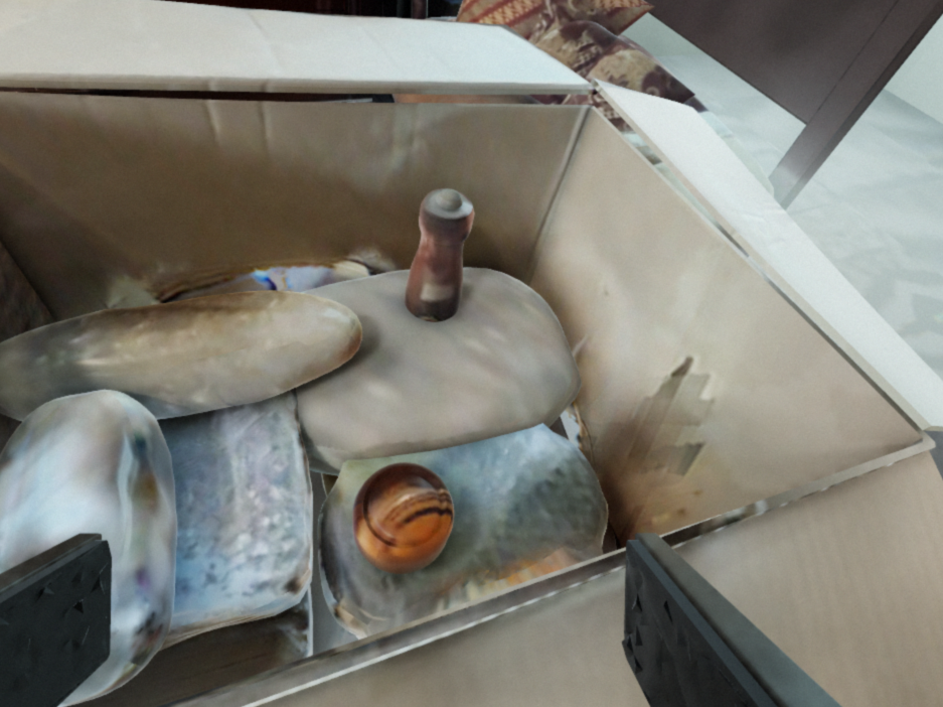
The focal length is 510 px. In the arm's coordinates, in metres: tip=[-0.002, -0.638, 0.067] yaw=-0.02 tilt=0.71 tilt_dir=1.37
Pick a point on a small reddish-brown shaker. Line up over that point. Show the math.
Small reddish-brown shaker: at (427, 293)
Going straight down, the gripper lands at: (363, 649)
Error right in the picture ≈ 0.023 m
Error up in the picture ≈ 0.266 m
Picture right, in the arm's axes = (cos(yaw), sin(yaw)) = (cos(-0.02), sin(-0.02)) = (1.000, -0.020)
Picture up, in the arm's axes = (-sin(yaw), cos(yaw)) = (0.020, 1.000)
Move = error right × picture right + error up × picture up = 0.023 × (1.000, -0.020) + 0.266 × (0.020, 1.000) = (0.028, 0.266) m
New position = tip + move = (-0.002, -0.638) + (0.028, 0.266) = (0.026, -0.372) m
Length of the move = √(0.028² + 0.266²) = 0.267 m
Lined up already (within 0.02 m)? 0.267 ≥ 0.02, so no
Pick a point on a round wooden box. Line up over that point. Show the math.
Round wooden box: at (411, 514)
Going straight down, the gripper lands at: (363, 649)
Error right in the picture ≈ 0.021 m
Error up in the picture ≈ 0.094 m
Picture right, in the arm's axes = (cos(yaw), sin(yaw)) = (cos(-0.02), sin(-0.02)) = (1.000, -0.020)
Picture up, in the arm's axes = (-sin(yaw), cos(yaw)) = (0.020, 1.000)
Move = error right × picture right + error up × picture up = 0.021 × (1.000, -0.020) + 0.094 × (0.020, 1.000) = (0.023, 0.094) m
New position = tip + move = (-0.002, -0.638) + (0.023, 0.094) = (0.021, -0.544) m
Length of the move = √(0.023² + 0.094²) = 0.097 m
Lined up already (within 0.02 m)? 0.097 ≥ 0.02, so no
